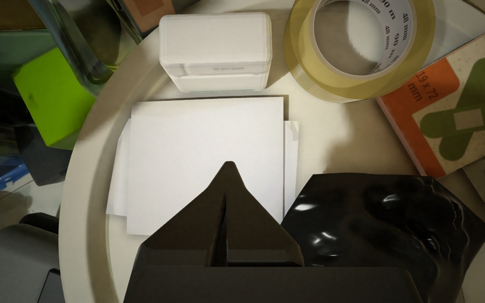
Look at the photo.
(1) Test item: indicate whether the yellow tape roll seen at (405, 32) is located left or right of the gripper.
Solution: right
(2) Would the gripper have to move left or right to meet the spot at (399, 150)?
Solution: right
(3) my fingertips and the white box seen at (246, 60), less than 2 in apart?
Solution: no
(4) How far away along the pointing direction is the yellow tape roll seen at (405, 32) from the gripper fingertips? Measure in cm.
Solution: 13.3
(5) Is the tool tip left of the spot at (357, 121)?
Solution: yes
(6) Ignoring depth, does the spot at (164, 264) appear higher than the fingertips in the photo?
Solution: no
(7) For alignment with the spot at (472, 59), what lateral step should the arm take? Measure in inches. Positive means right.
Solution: +7.6
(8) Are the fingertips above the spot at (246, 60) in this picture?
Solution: no
